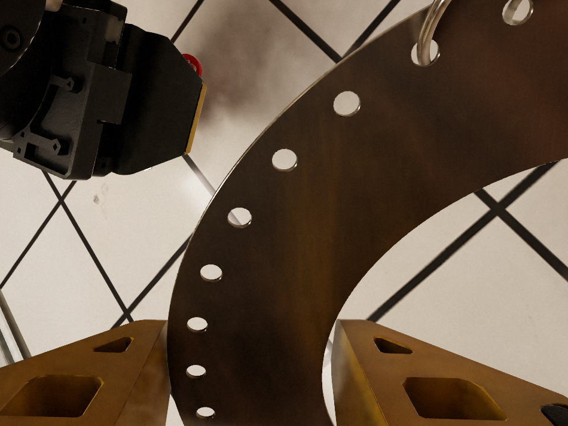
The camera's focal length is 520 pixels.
Q: Measure the straight-line distance from the spot at column 161, row 315 to the spot at column 415, row 149.
a: 26.4 centimeters
b: 46.8 centimeters
A: a
Q: What is the depth value of the grey brown ring at pixel column 463, row 115?
a: 6.9 centimeters
b: 15.8 centimeters
c: 4.6 centimeters
d: 10.5 centimeters
A: a
Q: Can you see whether the spot at column 201, row 73 or the spot at column 53, row 384 is farther from the camera?
a: the spot at column 53, row 384
b: the spot at column 201, row 73
A: b
Q: Next: the spot at column 253, row 292 or the spot at column 554, row 3, which is closer to the camera?
a: the spot at column 554, row 3
b: the spot at column 253, row 292
A: a
Q: What's the camera's distance to the spot at column 161, row 315?
a: 64.7 centimeters
b: 30.9 centimeters
c: 135.6 centimeters
d: 14.8 centimeters
A: b
Q: Could you estimate how far the spot at column 477, row 118 is from the camera?
a: 12.3 centimeters
b: 7.0 centimeters
A: b
Q: The spot at column 415, row 149 is how far from the camera?
a: 7.2 centimeters
b: 14.8 centimeters
c: 30.8 centimeters
A: a
